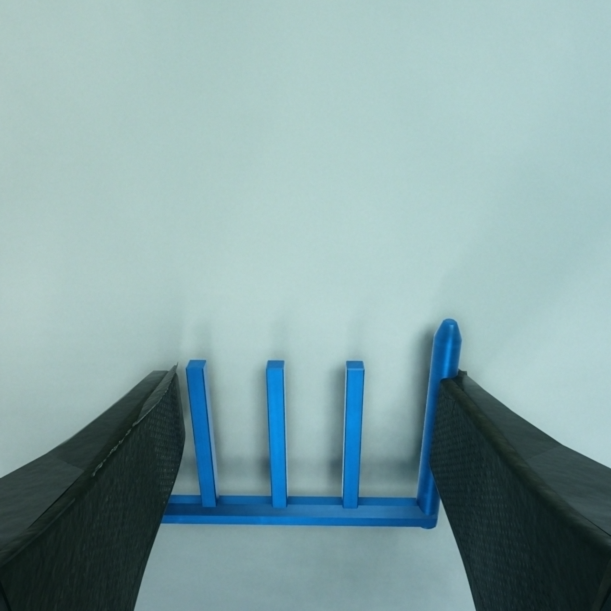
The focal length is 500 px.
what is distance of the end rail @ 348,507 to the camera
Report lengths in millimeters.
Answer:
128 mm
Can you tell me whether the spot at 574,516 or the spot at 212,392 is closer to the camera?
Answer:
The spot at 574,516
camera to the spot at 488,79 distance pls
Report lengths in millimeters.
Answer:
97 mm
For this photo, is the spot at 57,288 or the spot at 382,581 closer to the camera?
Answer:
The spot at 57,288
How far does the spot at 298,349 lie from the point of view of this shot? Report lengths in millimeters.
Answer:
122 mm
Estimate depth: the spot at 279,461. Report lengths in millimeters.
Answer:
122 mm
